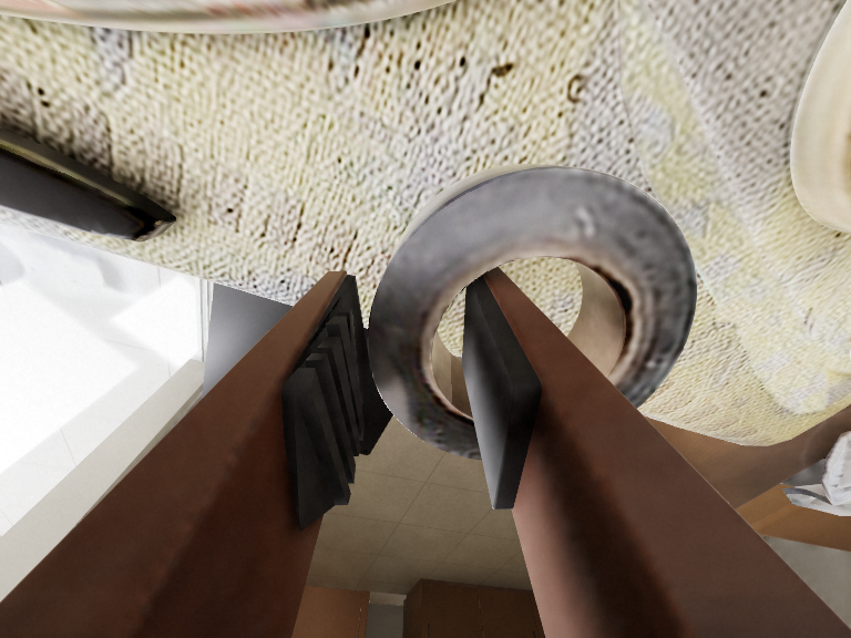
- the black handled knife located at x=75, y=205 offset left or right of the gripper: 10.4 cm left
- the black handled knife located at x=75, y=205 vertical alignment error from the tool axis, hand camera: 2.1 cm up
- TCP to the black handled knife located at x=75, y=205 along tool axis: 3.8 cm
